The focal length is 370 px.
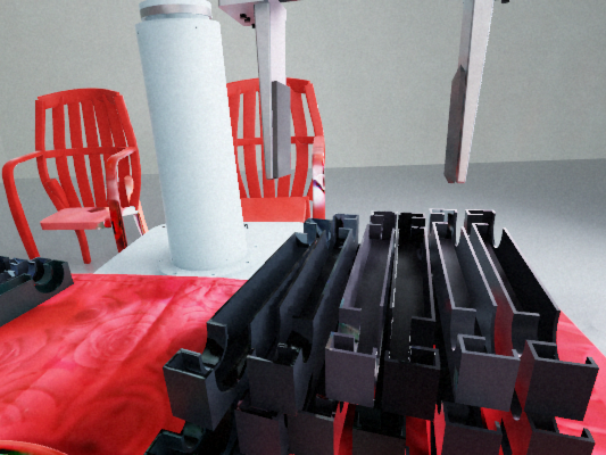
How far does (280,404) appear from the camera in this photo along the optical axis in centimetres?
17.3

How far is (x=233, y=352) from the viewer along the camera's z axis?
0.210 m

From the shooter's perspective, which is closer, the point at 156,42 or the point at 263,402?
the point at 263,402

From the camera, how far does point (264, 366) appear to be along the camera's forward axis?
0.167 metres

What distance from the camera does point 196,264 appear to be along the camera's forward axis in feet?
2.646

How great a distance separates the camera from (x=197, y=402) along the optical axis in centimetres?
16.1

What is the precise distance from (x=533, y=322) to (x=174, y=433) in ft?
0.591

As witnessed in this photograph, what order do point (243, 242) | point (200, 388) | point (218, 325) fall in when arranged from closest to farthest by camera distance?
1. point (200, 388)
2. point (218, 325)
3. point (243, 242)

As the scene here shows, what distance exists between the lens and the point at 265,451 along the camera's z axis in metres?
0.180

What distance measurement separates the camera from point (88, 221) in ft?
4.305

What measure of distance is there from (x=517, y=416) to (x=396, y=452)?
69mm

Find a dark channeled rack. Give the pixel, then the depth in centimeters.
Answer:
(476,333), 22.2 centimeters

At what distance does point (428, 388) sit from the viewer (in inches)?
6.42

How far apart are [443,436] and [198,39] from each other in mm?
711

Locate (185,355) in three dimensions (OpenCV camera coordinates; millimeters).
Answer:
(-54, 59, 170)

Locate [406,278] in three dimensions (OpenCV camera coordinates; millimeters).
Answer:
(77, 38, 285)

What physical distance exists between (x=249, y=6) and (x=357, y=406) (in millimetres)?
206

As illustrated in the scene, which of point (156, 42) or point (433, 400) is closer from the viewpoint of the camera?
point (433, 400)
